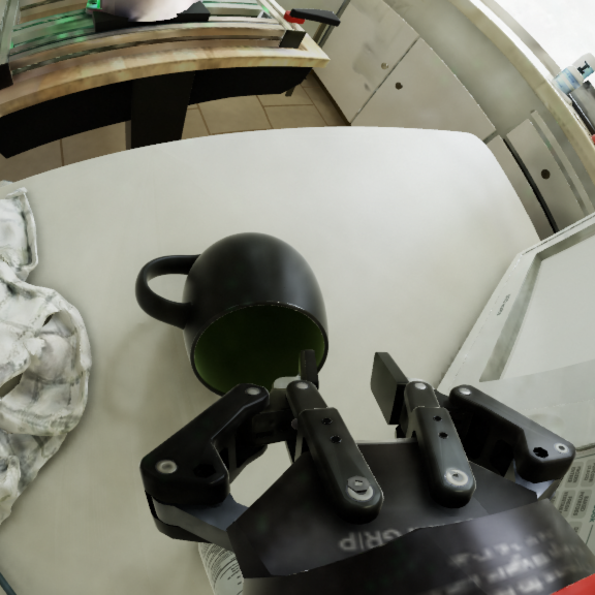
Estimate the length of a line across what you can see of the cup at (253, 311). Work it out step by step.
Actual span ≈ 9.1 cm
Edges: (182, 333), (321, 291)
Span in the image = √((321 − 182)² + (333 − 291)²) = 145 px
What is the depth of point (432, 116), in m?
1.095
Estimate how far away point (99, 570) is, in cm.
18.5
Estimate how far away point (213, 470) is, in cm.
7.7
